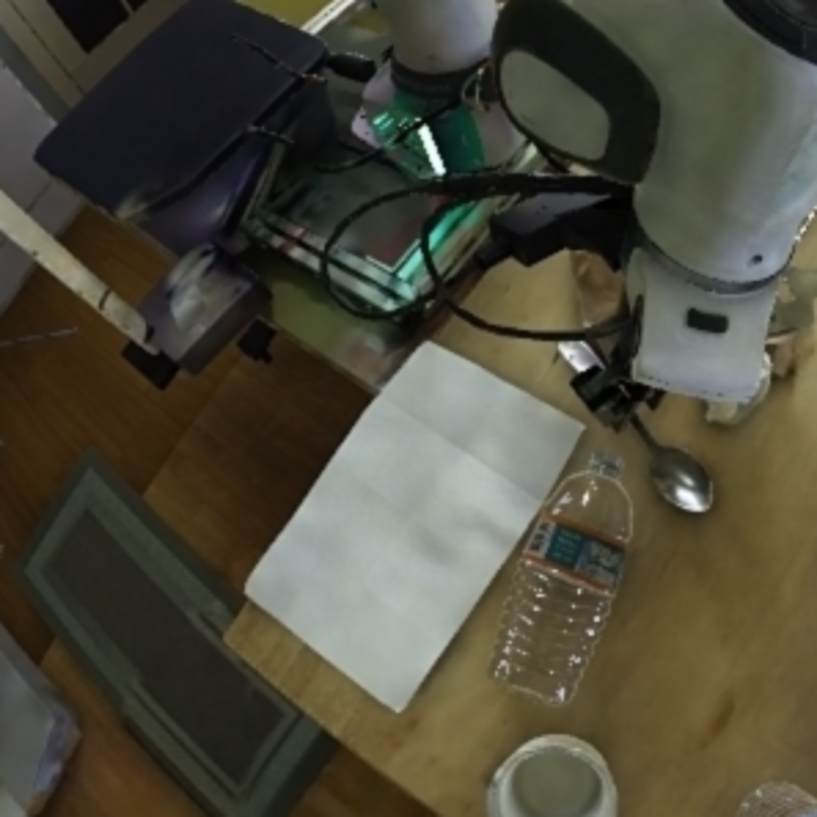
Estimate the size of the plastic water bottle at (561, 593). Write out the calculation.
Physical span ~ 19.3 cm
Endpoints: (526, 698), (609, 451)
Apparent span = sqrt((609 - 526)**2 + (698 - 451)**2) = 261 px
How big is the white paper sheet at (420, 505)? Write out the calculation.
Physical span ~ 27.7 cm
Endpoints: (319, 652), (505, 382)
Apparent span = sqrt((505 - 319)**2 + (652 - 382)**2) = 328 px
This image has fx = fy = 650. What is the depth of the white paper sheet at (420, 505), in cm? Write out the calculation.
Depth = focal length * physical span / apparent span = 650 * 27.7 / 328 = 54.9 cm
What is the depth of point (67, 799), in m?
1.389
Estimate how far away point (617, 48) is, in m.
0.232
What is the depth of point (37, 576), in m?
1.612
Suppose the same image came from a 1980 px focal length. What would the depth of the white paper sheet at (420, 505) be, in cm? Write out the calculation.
Depth = focal length * physical span / apparent span = 1980 * 27.7 / 328 = 167.2 cm
